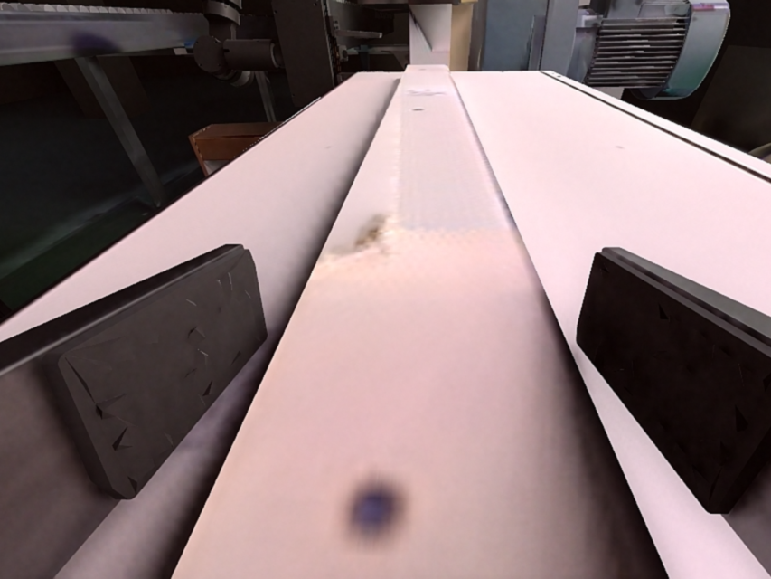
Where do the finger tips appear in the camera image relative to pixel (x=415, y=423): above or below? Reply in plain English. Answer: The finger tips appear above pixel (x=415, y=423) in the camera image.
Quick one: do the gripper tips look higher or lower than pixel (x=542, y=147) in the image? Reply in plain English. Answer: In the image, the gripper tips appear lower than pixel (x=542, y=147).
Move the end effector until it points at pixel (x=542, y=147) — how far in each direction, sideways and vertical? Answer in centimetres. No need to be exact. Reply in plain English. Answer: To point right at pixel (x=542, y=147), I need to shift 8 centimeters to the right and 3 centimeters up.
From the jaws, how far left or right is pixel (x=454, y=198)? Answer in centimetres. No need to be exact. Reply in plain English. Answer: Relative to the jaws, the side-to-side position of pixel (x=454, y=198) is 1 centimeter to the right.
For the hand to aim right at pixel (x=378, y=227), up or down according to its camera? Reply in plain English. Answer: In the gripper's camera frame, the direction toward pixel (x=378, y=227) is up.
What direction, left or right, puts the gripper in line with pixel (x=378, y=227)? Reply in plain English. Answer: To reach pixel (x=378, y=227), the hand has to go left.
